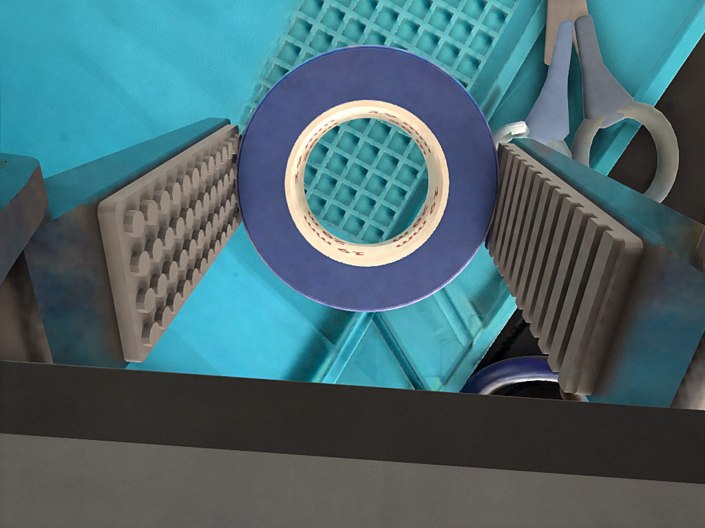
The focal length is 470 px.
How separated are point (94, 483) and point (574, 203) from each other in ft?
0.202

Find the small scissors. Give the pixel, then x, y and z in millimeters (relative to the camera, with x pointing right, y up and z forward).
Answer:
[564,15], at (65, 77, 146)

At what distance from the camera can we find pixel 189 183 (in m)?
0.071

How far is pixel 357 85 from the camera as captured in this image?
0.305 feet

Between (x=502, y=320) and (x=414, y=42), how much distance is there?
10.2 centimetres

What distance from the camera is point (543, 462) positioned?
22mm

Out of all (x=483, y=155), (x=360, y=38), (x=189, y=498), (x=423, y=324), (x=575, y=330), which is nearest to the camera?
(x=189, y=498)

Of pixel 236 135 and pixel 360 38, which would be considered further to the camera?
pixel 360 38

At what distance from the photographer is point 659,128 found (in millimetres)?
148

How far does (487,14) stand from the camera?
15.7cm

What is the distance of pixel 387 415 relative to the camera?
24mm

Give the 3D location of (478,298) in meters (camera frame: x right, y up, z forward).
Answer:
(0.047, -0.013, 0.175)

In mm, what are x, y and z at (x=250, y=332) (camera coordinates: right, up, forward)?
(-39, -26, 180)

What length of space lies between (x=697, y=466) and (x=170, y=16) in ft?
0.597

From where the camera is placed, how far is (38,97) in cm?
16.7

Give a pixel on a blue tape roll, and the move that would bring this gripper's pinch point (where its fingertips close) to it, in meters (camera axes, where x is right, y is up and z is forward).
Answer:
(351, 75), offset (-0.003, 0.018, -0.013)

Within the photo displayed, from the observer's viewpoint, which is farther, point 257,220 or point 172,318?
point 257,220

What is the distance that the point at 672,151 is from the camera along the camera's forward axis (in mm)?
148

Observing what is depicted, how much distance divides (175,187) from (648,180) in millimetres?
169
